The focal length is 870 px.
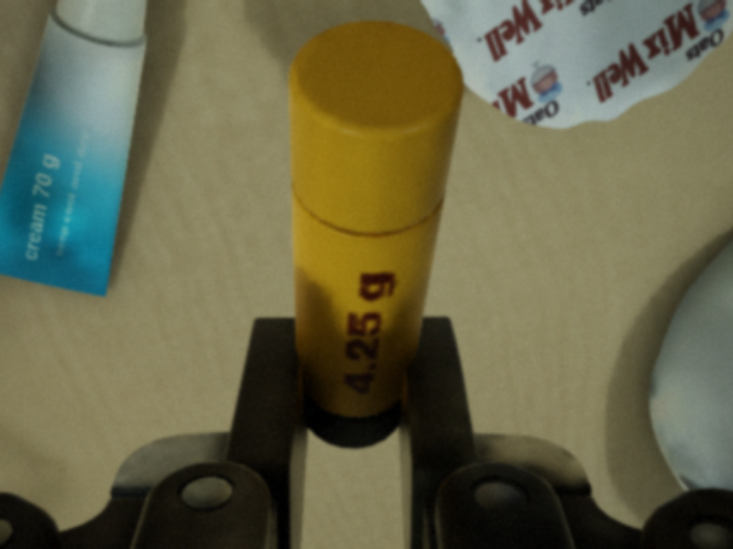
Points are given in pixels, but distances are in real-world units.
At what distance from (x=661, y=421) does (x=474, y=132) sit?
0.163m

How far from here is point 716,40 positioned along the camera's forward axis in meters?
0.251

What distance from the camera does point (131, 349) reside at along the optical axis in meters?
0.374

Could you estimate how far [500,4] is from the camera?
0.239 m

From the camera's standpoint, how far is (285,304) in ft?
1.221

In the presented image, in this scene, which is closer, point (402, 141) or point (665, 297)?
point (402, 141)

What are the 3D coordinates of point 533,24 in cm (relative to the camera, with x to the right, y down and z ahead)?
(4.6, -6.9, 24.2)

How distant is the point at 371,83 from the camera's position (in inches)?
3.04

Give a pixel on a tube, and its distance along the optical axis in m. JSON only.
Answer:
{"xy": [43, 218], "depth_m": 0.323}

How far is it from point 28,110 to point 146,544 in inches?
10.16

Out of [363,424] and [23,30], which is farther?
[23,30]

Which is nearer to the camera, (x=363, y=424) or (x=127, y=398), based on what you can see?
(x=363, y=424)

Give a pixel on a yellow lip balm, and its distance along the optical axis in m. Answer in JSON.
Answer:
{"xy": [371, 275], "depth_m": 0.089}

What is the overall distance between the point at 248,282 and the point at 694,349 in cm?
19.1

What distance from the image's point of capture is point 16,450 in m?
0.393

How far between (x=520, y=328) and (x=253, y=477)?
0.318m

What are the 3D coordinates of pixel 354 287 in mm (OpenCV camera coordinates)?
(-1, 1, 91)

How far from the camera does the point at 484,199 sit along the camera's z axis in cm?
35.9

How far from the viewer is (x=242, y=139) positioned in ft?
1.102
